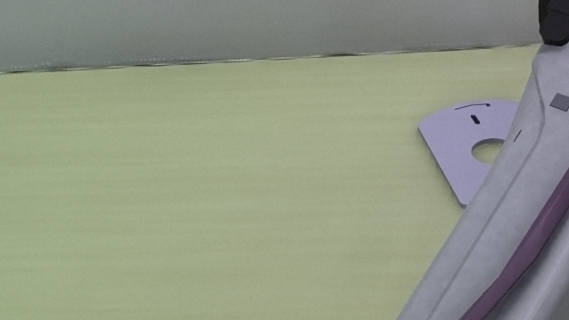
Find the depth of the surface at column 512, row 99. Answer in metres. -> 1.008
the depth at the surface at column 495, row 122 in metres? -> 0.985
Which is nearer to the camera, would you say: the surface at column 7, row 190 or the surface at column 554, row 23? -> surface at column 554, row 23
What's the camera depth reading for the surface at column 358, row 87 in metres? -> 1.028
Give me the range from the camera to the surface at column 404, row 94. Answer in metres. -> 1.019
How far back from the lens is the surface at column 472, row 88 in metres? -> 1.019
